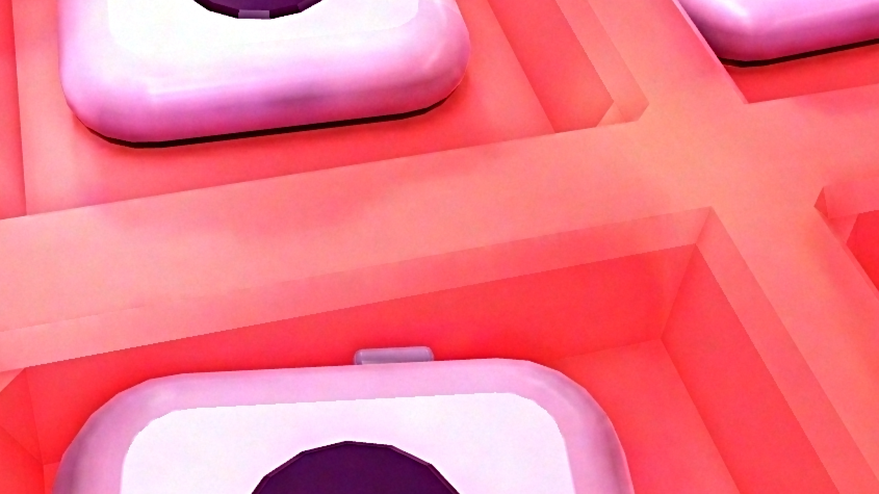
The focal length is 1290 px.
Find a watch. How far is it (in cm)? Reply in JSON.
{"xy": [181, 7], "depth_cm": 14.4}
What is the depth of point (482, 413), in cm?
10.6
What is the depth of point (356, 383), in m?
0.108
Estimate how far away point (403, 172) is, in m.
0.126
